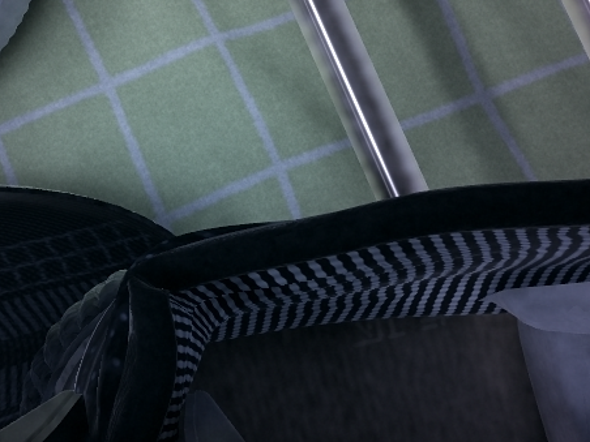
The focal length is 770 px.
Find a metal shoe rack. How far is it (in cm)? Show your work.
Pixel: (384, 128)
Endpoints: (317, 66), (363, 45)
Size in the image = √((363 - 317)² + (66 - 45)²) = 51 px
Real size ≈ 1.2 cm
Distance = focal length × real size / size in the image = 770 × 1.2 / 51 = 18.1 cm
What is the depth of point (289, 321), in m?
0.14
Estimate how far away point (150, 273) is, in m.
0.10
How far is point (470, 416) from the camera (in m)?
0.15
